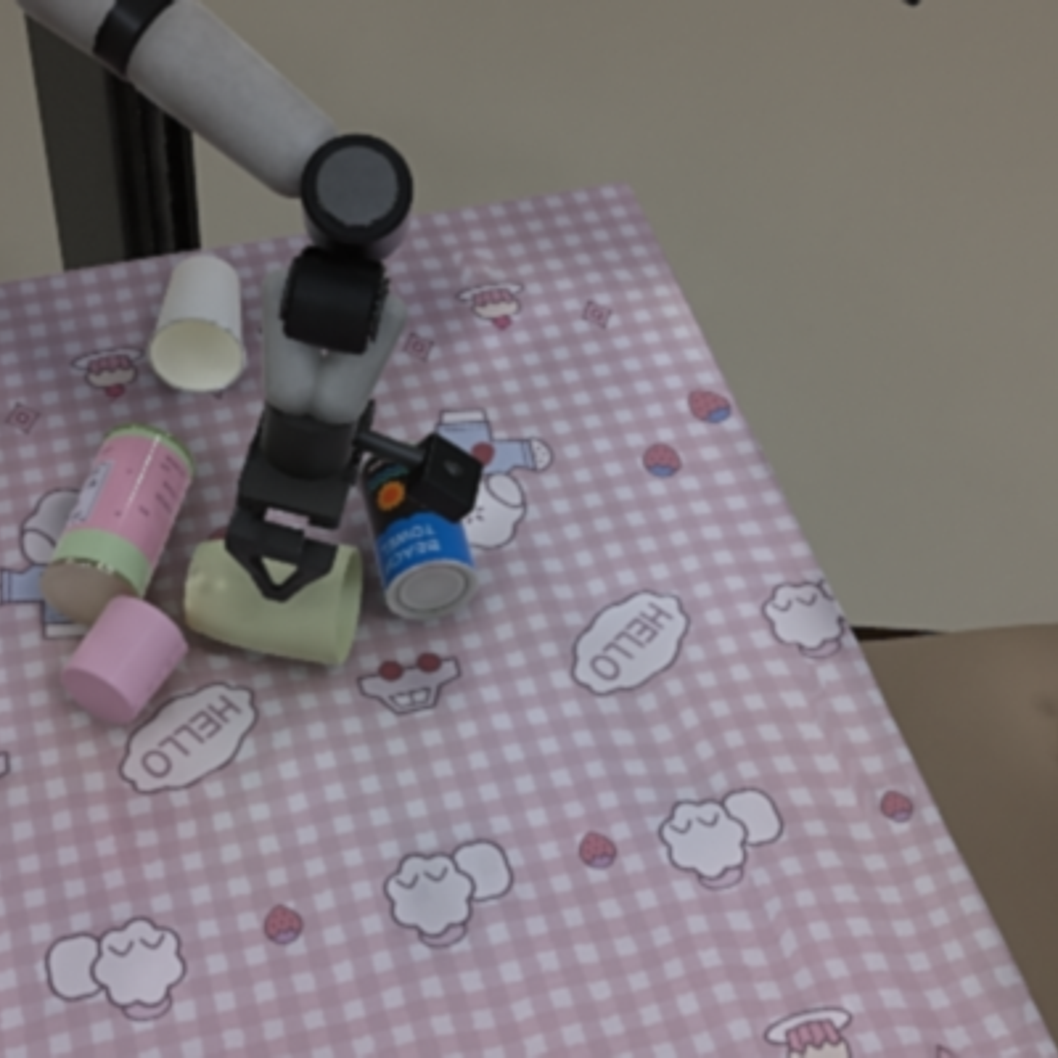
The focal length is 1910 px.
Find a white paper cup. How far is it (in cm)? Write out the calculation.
Location: (197, 355)
Edges: (195, 257), (195, 394)
Size in pixels = 394 − 257 = 137 px
Physical size ≈ 10.7 cm
Distance from the camera = focal length × physical size / size in pixels = 1910 × 10.7 / 137 = 149.2 cm
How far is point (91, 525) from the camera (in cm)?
129.1
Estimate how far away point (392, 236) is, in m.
1.086
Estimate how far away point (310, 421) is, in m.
1.129
